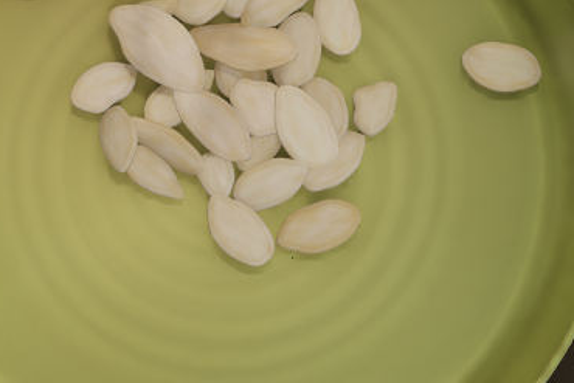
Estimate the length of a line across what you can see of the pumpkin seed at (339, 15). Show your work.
True span ≈ 1.1 cm
Opposite edges: (316, 24), (356, 10)
Span in the image = √((356 − 316)² + (24 − 10)²) = 42 px
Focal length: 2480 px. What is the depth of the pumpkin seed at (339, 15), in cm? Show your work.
Distance from the camera = focal length × true span ÷ span in the image = 2480 × 1.1 ÷ 42 = 65.0 cm
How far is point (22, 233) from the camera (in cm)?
59.8
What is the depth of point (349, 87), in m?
0.606
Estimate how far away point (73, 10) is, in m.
0.613
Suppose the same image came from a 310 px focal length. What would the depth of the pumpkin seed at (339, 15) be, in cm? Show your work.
Distance from the camera = focal length × true span ÷ span in the image = 310 × 1.1 ÷ 42 = 8.1 cm
